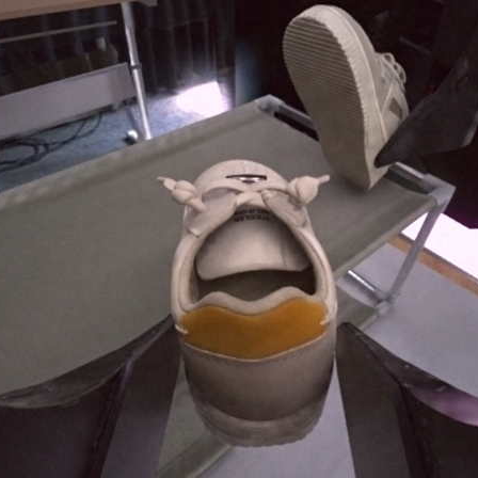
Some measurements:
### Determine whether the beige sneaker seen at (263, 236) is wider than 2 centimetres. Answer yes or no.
yes

